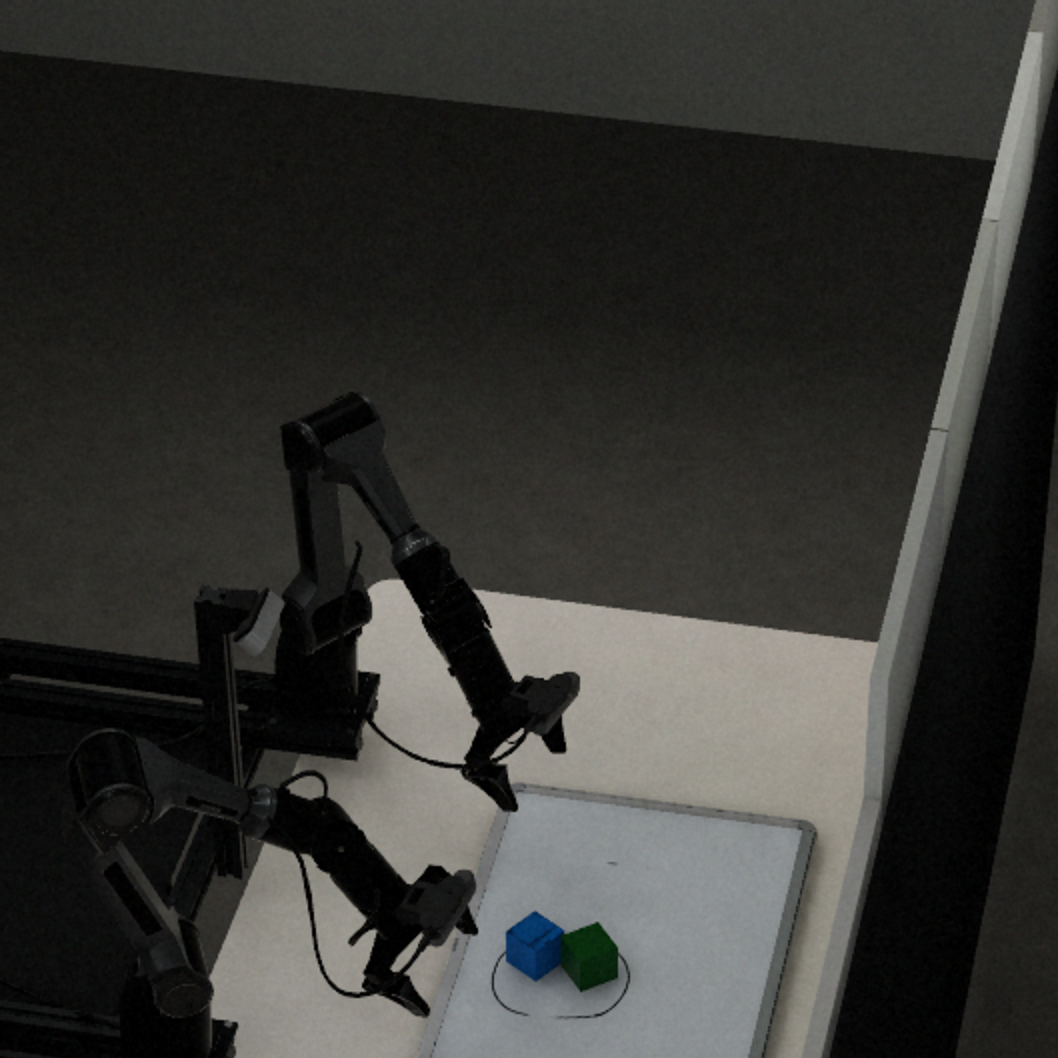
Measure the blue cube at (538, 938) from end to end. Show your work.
Physical span ≈ 6.4 cm
Edges: (518, 969), (550, 922)
Span in the image = √((550 − 518)² + (969 − 922)²) = 57 px
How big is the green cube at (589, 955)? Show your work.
Physical span ≈ 6.6 cm
Edges: (579, 928), (599, 983)
Span in the image = √((599 − 579)² + (983 − 928)²) = 59 px
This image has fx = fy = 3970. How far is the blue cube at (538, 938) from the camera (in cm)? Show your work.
Depth = focal length × physical span / span in the image = 3970 × 6.4 / 57 = 445.8 cm
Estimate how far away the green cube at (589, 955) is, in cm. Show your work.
Depth = focal length × physical span / span in the image = 3970 × 6.6 / 59 = 444.1 cm
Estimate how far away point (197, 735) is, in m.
4.708
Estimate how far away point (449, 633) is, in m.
4.356
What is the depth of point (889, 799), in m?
3.769
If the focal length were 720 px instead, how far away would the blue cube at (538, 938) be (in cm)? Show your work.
Depth = focal length × physical span / span in the image = 720 × 6.4 / 57 = 80.8 cm
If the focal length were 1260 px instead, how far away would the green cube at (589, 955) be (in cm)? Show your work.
Depth = focal length × physical span / span in the image = 1260 × 6.6 / 59 = 140.9 cm
